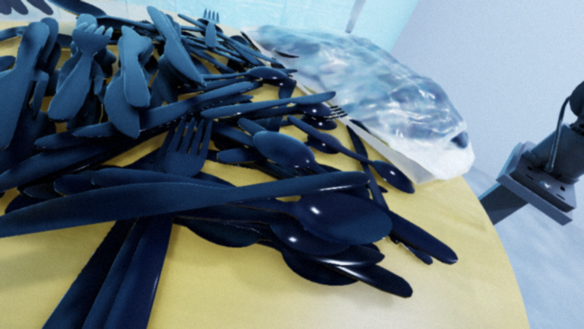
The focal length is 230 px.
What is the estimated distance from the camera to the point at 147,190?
0.311 ft

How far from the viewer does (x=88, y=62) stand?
0.549 feet

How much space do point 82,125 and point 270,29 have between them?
29.9 centimetres

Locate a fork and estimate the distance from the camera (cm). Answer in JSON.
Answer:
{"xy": [224, 54], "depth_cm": 28.7}

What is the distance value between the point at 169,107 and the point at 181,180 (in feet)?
0.280

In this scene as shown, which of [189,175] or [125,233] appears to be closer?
[125,233]

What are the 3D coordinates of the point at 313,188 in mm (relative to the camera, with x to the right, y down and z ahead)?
(11, 13, 122)

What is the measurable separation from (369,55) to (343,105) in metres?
0.097

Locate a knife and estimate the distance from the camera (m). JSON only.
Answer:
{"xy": [32, 37], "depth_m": 0.171}

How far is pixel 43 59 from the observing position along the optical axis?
16.7 centimetres

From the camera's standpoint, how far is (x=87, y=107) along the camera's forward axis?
14.8 centimetres

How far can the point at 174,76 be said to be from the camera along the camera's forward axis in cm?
20.4

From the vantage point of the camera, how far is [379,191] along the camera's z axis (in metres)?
0.190

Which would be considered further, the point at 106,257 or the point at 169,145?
the point at 169,145

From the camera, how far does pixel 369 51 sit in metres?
0.325

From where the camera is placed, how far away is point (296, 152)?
5.86 inches

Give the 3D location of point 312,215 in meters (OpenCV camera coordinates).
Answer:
(0.010, 0.026, 0.119)

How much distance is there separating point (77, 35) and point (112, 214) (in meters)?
0.180

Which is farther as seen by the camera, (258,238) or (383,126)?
(383,126)
